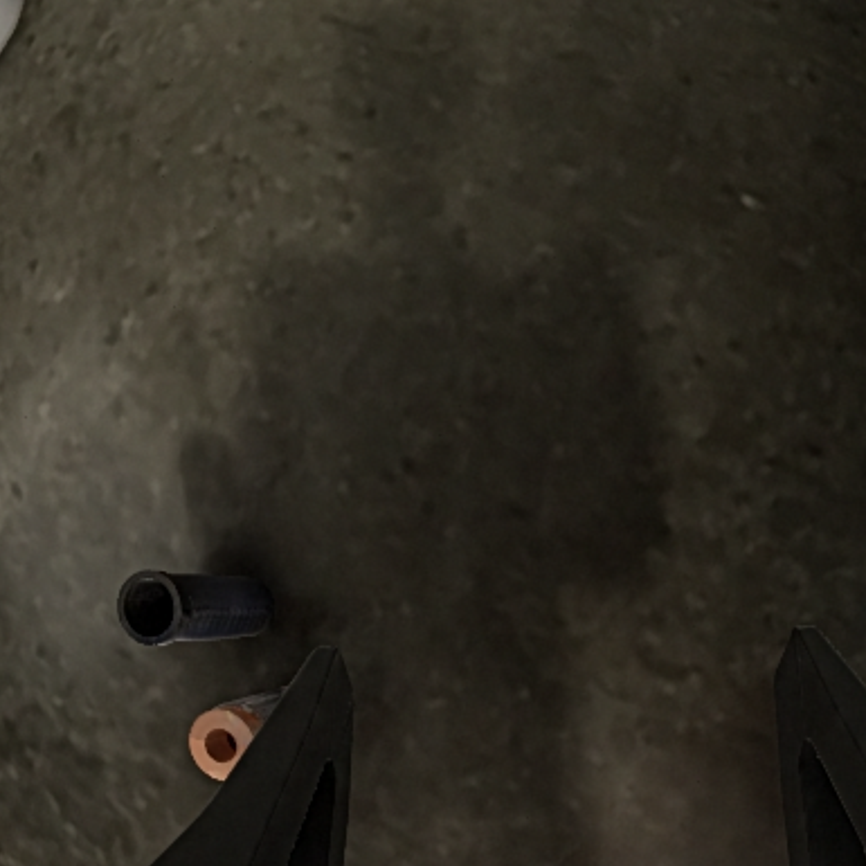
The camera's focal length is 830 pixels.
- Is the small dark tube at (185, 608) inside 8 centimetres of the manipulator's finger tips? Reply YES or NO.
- NO
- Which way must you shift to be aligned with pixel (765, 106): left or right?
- right
